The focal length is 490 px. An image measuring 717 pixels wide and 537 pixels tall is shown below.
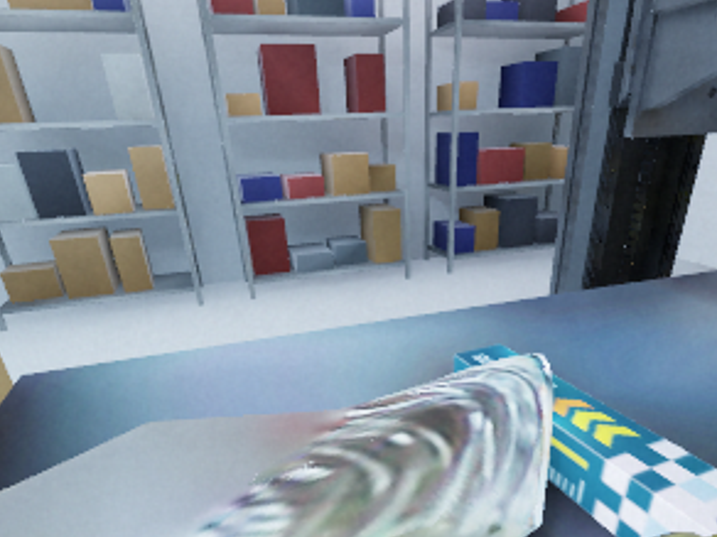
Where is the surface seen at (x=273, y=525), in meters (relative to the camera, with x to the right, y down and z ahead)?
(-0.026, 0.080, 0.132)

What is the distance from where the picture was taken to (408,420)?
18.4cm

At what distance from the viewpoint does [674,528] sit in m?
0.140

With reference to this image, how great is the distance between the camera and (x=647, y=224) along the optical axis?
68.9 cm

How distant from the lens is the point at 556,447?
0.193 metres

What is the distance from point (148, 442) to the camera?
193 millimetres

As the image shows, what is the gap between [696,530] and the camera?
133mm

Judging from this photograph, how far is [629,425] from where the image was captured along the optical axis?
0.619 feet

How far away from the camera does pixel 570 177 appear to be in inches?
28.58

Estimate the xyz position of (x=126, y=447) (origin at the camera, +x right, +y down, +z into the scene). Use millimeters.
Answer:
(-94, 77, 190)

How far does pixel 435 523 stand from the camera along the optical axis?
0.134 metres
